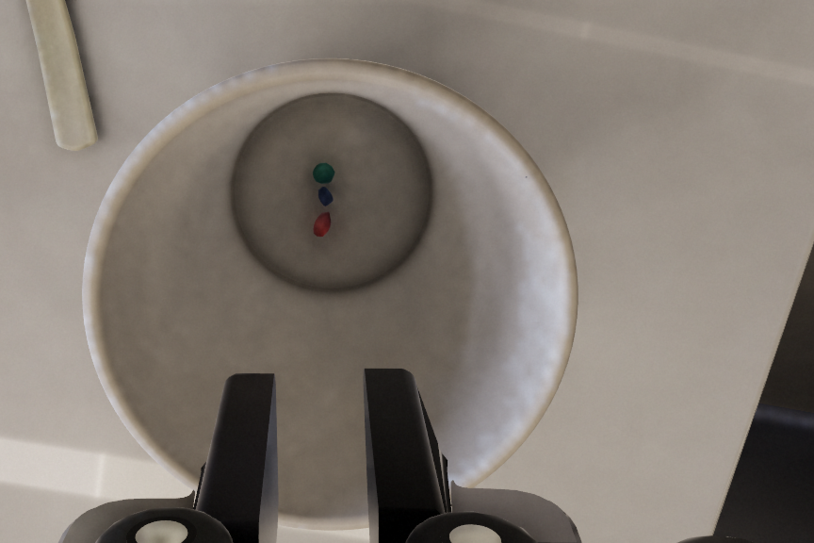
* **the knife at (71, 133) forward offset from the gripper tips along the approach axis:** 155 mm
* **the spot at pixel (106, 478) along-axis offset from the fingertips:** 159 mm
* **gripper-frame up/down to the knife at (71, 133):** 19 mm up
* **gripper line to the spot at pixel (106, 478), vertical (wrist cam):** 93 mm down
* **lateral gap from the gripper to the knife at (71, 133):** 74 mm to the left
* **end effector lateral offset to the spot at pixel (106, 478):** 73 mm to the left
* **the spot at pixel (520, 314) lateral position vs fingertips:** 38 mm to the right
